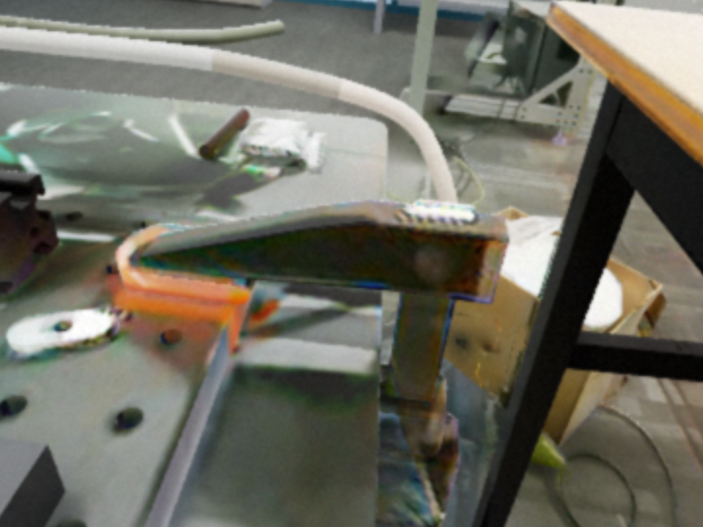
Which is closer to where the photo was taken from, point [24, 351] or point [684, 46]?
point [24, 351]
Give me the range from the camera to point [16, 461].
approx. 0.091 metres
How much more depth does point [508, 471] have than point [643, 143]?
approx. 0.312 metres
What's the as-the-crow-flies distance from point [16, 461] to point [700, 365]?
approx. 0.691 metres
